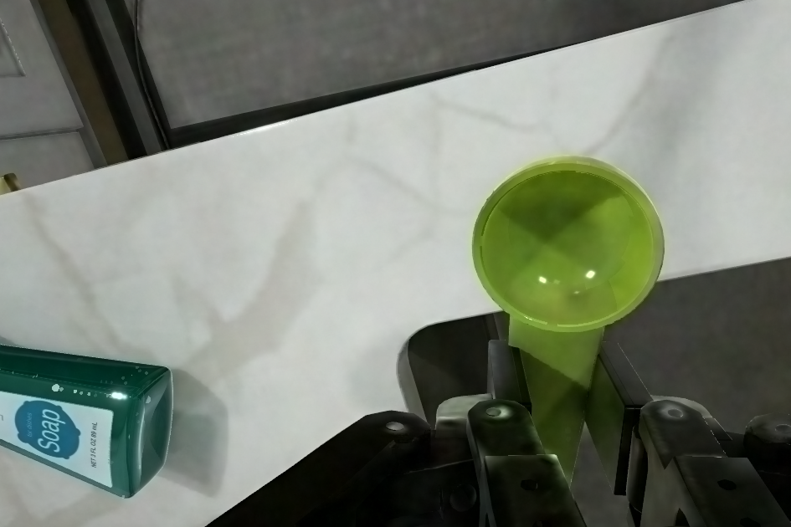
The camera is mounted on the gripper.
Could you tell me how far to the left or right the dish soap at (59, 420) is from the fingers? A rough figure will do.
17 cm to the left
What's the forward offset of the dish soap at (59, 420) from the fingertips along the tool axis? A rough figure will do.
Roughly 8 cm
